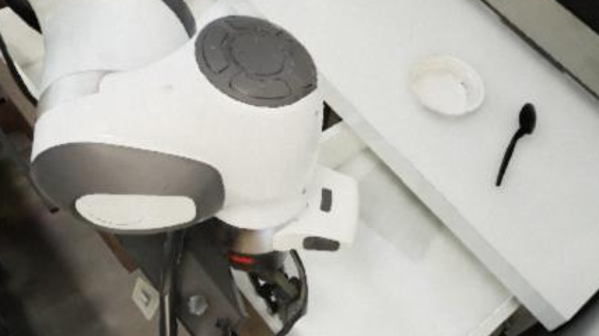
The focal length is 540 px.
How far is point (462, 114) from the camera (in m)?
0.635
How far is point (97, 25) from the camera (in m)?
0.328
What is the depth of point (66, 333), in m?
1.285
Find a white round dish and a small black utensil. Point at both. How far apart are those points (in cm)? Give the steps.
White round dish: at (438, 84), depth ≈ 66.9 cm
Small black utensil: at (528, 114), depth ≈ 64.5 cm
Offset in the image plane ≈ 11.2 cm
Depth offset = 66.9 - 64.5 = 2.4 cm
Total distance = √(offset in the image plane² + depth offset²) = √(11.2² + 2.4²) = 11.5 cm
